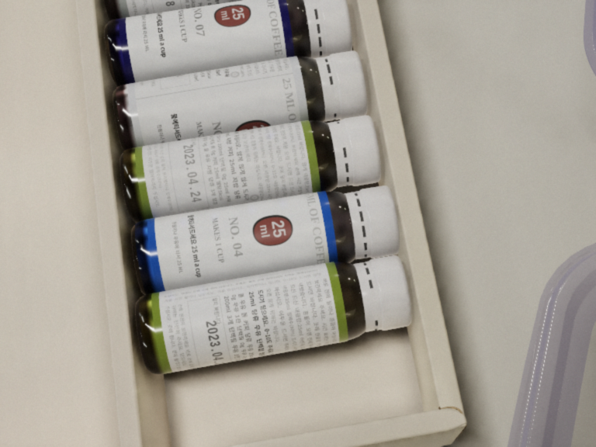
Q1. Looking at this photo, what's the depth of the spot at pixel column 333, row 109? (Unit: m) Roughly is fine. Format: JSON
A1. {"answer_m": 0.34}

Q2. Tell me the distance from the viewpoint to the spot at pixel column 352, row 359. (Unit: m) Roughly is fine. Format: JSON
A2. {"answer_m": 0.33}

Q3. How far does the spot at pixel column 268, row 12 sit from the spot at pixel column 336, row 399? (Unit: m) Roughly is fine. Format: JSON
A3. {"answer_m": 0.12}

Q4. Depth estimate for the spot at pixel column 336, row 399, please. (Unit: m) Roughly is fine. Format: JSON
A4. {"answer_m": 0.32}

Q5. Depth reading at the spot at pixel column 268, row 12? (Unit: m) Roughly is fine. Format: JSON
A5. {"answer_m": 0.35}

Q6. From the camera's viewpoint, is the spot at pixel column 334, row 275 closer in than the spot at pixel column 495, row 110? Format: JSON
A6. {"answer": true}

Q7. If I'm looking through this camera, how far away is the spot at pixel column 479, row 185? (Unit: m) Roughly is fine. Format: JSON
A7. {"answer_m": 0.35}

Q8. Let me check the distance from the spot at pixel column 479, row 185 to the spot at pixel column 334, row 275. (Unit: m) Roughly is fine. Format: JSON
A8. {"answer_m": 0.07}

